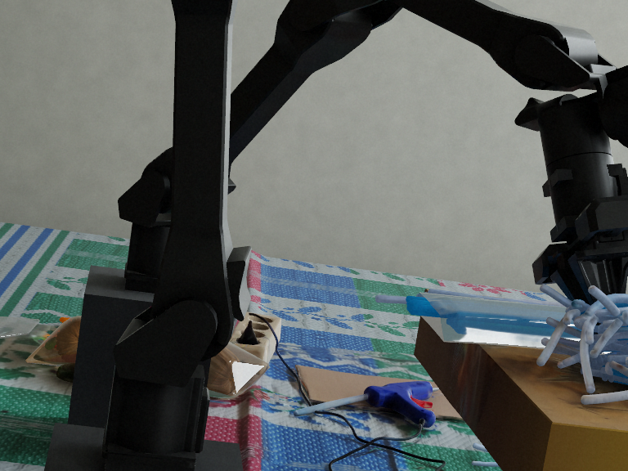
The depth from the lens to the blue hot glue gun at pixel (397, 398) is 6.1 ft.
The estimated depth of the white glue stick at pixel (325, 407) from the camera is 6.0 ft.
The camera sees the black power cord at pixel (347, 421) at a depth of 5.8 ft.
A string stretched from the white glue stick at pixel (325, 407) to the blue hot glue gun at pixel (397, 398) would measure 0.3 ft.
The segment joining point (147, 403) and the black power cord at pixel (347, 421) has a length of 2.6 ft.
